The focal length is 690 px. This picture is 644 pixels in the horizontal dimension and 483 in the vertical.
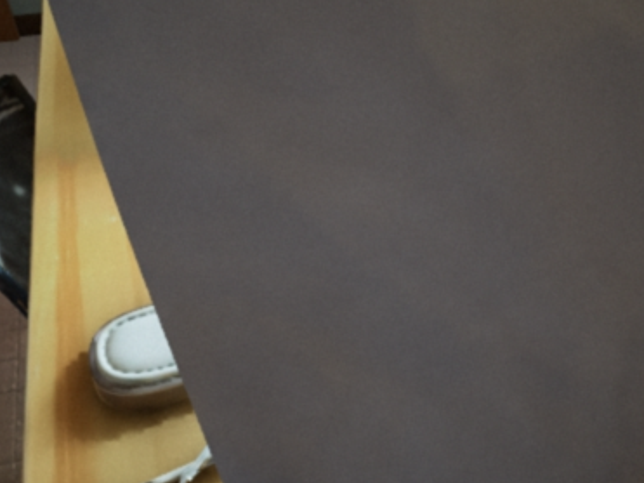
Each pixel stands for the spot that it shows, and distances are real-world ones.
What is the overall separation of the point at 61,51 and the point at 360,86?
690 millimetres

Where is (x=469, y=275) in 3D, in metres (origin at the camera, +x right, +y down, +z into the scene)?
(0.007, 0.002, 0.030)

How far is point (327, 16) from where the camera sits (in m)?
0.028

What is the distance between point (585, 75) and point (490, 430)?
0.71 inches

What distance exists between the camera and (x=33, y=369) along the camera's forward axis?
0.381 meters

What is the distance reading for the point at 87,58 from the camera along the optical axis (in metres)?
0.031

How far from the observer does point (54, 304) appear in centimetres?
41.6

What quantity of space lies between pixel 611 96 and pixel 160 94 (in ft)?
0.062

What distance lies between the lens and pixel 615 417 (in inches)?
1.21

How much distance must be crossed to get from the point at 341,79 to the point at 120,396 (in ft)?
1.146

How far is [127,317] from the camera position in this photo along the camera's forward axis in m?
0.387

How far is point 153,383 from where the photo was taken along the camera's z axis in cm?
35.6

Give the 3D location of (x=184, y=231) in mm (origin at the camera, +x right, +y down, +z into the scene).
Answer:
(-7, 0, 34)

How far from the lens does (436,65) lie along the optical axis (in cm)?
2.7

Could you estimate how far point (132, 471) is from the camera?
334 millimetres

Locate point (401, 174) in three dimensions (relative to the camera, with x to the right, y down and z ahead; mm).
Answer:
(3, -3, 30)

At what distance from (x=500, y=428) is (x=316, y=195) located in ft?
0.049
